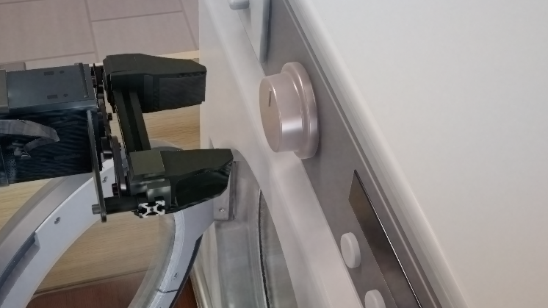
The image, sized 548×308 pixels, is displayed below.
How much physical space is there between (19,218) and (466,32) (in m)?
0.271

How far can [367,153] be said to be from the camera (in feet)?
1.049

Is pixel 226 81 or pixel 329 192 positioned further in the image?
pixel 226 81

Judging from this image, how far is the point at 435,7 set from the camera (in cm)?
36.5

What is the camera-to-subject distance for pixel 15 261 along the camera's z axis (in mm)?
442

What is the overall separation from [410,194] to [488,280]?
0.143 ft

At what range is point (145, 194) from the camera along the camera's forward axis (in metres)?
0.345

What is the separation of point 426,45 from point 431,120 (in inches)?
1.96

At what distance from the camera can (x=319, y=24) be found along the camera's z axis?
1.151 ft

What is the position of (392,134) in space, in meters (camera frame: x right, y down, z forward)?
(0.047, -0.008, 0.304)

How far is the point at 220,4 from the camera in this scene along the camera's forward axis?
51.8 cm

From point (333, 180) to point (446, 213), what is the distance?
0.092 meters

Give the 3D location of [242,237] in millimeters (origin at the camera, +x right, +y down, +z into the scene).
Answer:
(-27, 72, 658)

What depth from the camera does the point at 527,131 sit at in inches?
12.18

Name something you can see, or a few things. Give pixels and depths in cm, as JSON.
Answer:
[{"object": "washing machine soap drawer", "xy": [249, 6], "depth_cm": 44.8}, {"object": "washing machine dial", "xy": [293, 102], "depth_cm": 36.8}]

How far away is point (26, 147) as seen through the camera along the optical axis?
1.114 ft

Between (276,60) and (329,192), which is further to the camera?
(276,60)

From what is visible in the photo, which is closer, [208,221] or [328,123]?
[328,123]
